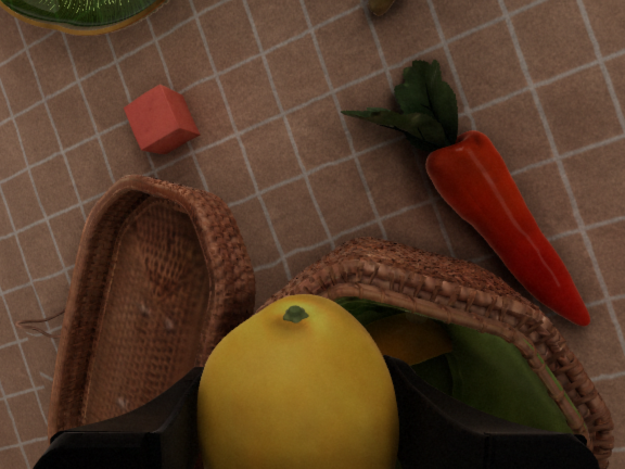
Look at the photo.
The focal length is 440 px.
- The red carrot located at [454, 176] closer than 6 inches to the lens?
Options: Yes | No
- No
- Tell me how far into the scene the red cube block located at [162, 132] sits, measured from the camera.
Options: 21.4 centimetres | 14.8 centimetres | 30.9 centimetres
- 30.9 centimetres
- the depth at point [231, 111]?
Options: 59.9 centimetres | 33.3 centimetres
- 33.3 centimetres
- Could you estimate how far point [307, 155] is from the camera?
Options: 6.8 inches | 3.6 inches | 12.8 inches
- 12.8 inches
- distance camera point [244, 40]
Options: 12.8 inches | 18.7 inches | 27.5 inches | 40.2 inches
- 12.8 inches
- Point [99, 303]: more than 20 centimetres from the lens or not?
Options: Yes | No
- Yes
